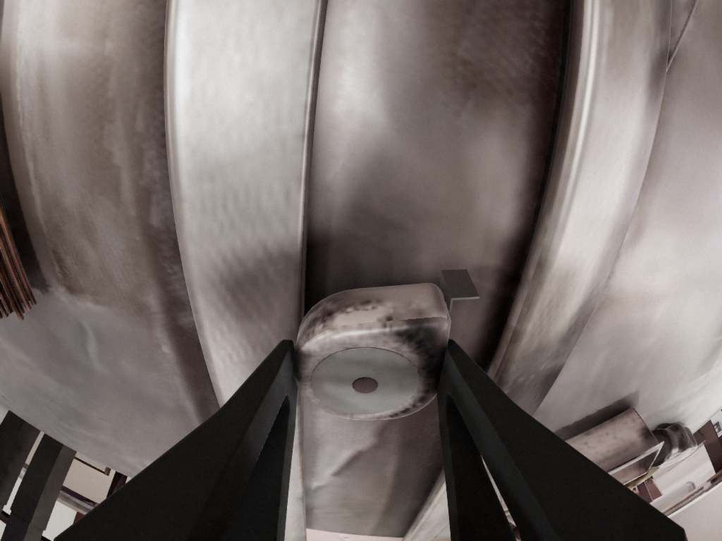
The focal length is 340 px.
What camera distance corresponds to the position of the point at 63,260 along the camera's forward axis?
0.098m

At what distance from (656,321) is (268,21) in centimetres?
18.3

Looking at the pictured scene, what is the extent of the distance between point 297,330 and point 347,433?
0.079 meters

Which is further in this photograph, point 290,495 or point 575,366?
point 290,495

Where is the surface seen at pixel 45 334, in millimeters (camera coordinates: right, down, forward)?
(-165, 34, 124)

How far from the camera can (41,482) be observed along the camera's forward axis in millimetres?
308

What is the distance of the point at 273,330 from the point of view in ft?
0.340

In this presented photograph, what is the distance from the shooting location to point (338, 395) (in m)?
0.093

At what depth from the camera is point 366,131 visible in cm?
7.8

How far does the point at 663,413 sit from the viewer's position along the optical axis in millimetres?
174

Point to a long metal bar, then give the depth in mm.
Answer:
(629, 58), 53 mm

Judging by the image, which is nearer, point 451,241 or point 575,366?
point 451,241

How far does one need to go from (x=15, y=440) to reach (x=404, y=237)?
2.385 ft

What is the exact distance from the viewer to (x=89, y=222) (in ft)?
0.294

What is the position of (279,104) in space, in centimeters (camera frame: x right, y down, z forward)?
(-1.8, -3.6, 6.7)

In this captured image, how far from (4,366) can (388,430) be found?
0.924 ft

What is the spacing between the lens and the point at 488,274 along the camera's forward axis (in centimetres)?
10.1

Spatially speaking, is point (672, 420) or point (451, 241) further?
point (672, 420)
